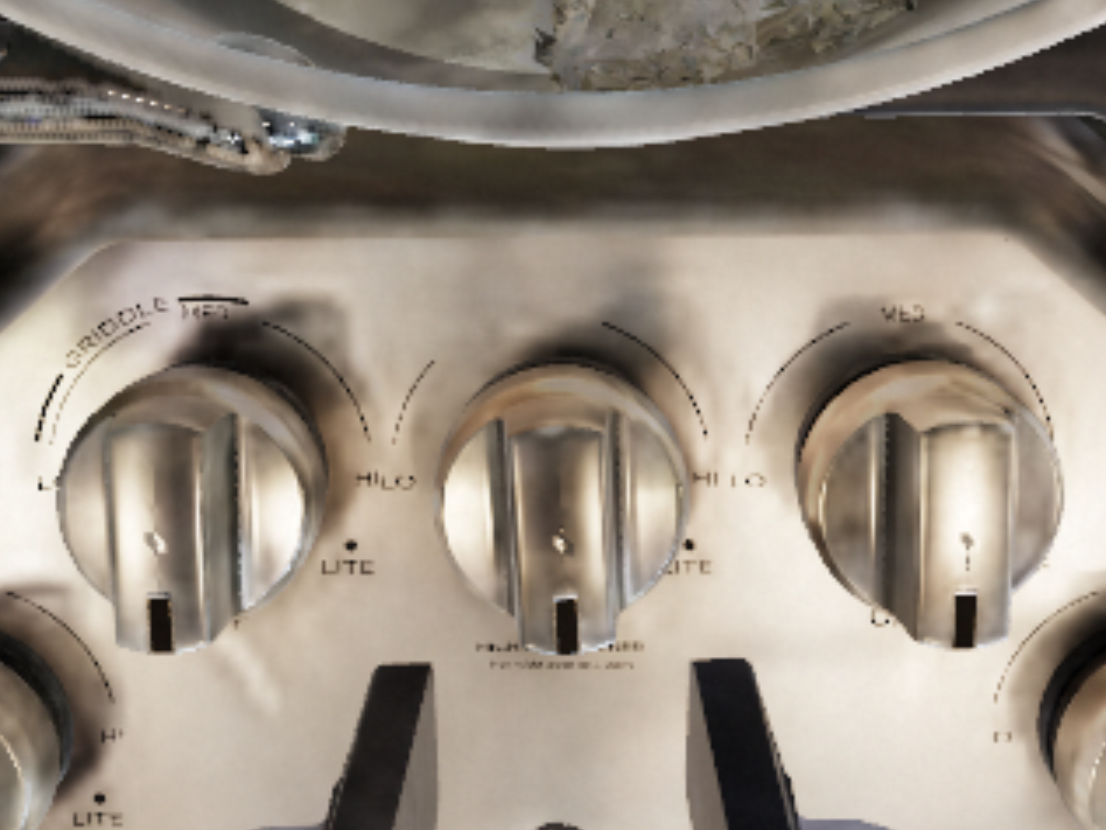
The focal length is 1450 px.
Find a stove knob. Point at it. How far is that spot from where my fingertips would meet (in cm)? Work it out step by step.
Where the fingertips would meet: pixel (561, 731), depth ≈ 17.6 cm
Stove knob: pixel (558, 558), depth ≈ 22.0 cm
Ahead = object depth − fingertip depth = 22.0 − 17.6 = 4.4 cm
Right of the fingertips ≈ -0.1 cm
Down from the fingertips ≈ -1.3 cm
Total distance = √(ahead² + right² + down²) = √(4.4² + (-0.1)² + (-1.3)²) = 4.6 cm
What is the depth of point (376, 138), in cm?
27.1
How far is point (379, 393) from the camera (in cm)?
25.7
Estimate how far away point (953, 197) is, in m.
0.26
